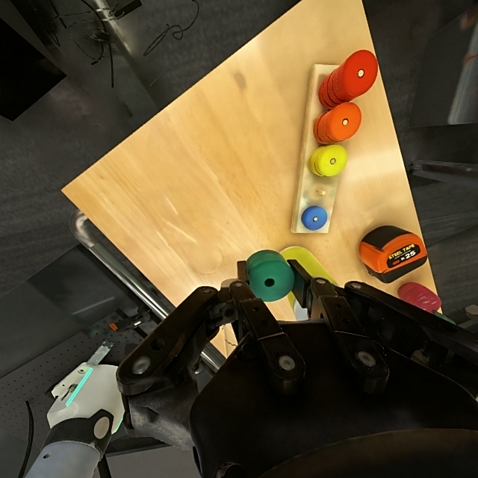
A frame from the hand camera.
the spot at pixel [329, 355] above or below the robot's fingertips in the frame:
below
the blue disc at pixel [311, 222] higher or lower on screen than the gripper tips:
higher
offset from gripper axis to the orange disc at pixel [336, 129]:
95 millimeters right; 131 millimeters up
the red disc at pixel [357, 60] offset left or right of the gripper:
98 millimeters right
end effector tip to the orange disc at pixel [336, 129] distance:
186 millimeters
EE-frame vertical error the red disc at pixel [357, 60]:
188 millimeters up
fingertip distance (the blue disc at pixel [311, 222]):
166 millimeters
